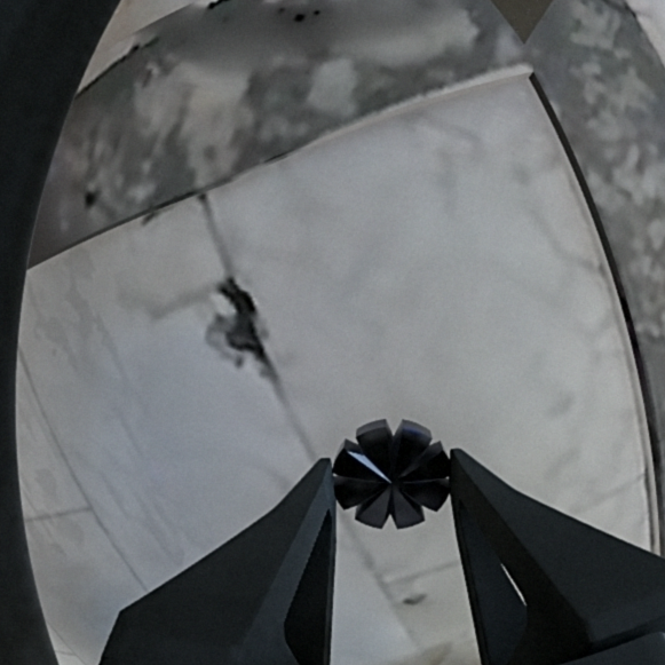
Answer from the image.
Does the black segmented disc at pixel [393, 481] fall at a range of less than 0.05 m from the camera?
No

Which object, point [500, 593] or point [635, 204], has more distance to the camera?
point [635, 204]

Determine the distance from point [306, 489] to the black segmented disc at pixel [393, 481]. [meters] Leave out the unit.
0.031

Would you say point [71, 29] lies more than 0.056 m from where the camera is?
Yes

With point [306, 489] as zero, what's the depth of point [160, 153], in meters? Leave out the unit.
0.053

